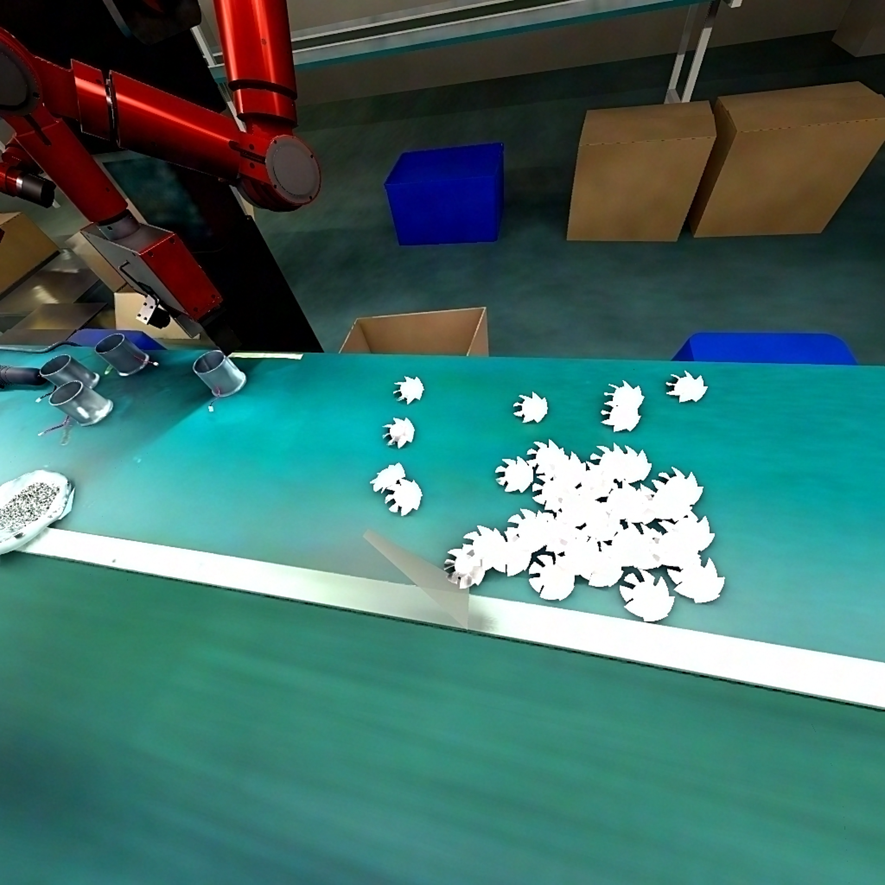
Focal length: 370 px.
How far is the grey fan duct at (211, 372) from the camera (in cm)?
57.8
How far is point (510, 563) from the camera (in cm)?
39.0
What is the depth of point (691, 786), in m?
0.287
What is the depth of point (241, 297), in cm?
91.2
